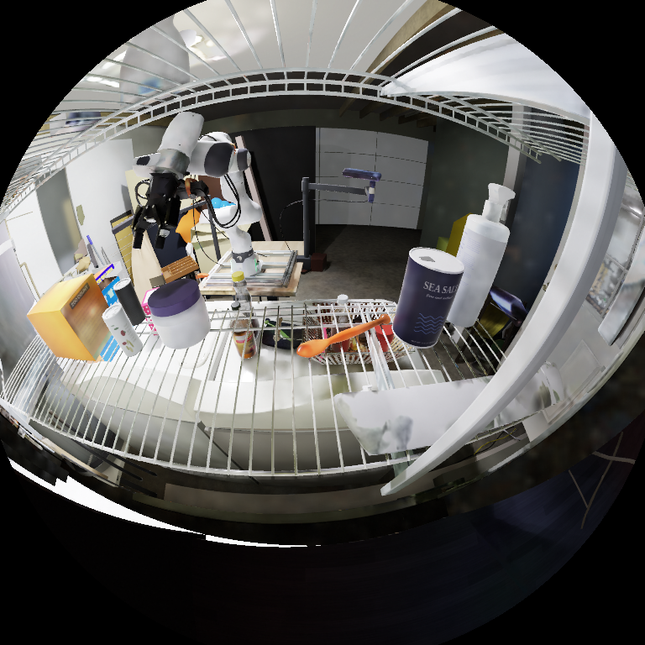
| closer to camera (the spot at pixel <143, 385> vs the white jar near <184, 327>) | white jar near <184, 327> |
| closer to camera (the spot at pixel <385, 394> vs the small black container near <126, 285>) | spot at pixel <385, 394> |
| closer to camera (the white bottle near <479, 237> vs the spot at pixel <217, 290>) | white bottle near <479, 237> |
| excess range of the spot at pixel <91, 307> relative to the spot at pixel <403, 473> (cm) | 6.9 |
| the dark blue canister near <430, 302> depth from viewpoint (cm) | 30.4 |
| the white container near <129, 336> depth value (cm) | 30.2 |
